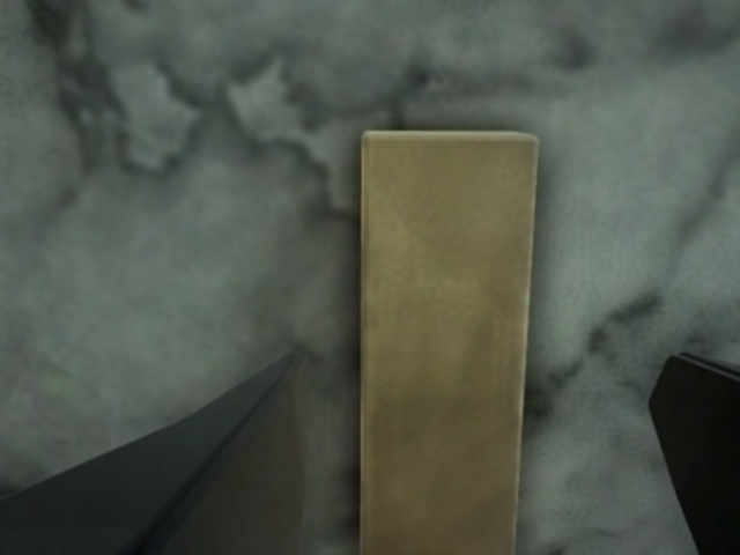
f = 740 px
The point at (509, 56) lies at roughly 11.6 cm from the camera.
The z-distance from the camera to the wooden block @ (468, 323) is 11.0 cm.
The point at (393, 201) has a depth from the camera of 10.6 cm.
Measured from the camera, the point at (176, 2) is 11.2 cm away.
